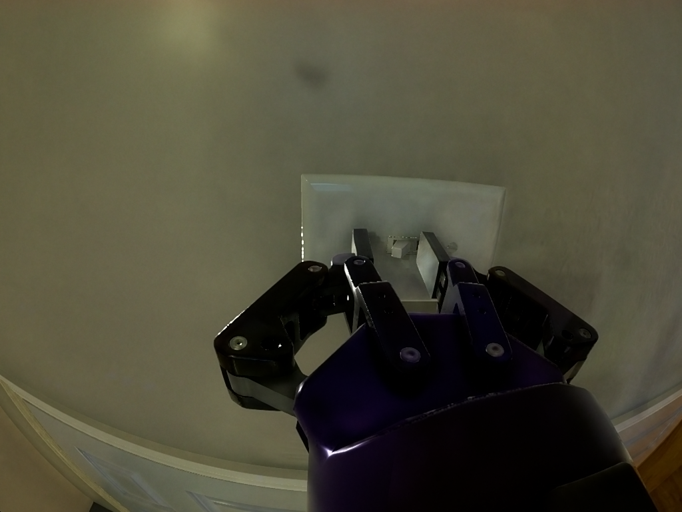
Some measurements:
If the hand keeps moving straight where it points, how far until the fingertips are level with pixel (579, 207)?
1.2 cm
If we only count the gripper's forward direction, how far is pixel (14, 218) from the fingertips?
1.7 cm
Gripper needs to face pixel (579, 207). What's the shift across and up/down?
14.7 cm right, 2.8 cm up
Pixel (190, 129) is the target. How far do I shift sideways and vertically to align?
12.0 cm left, 7.1 cm up
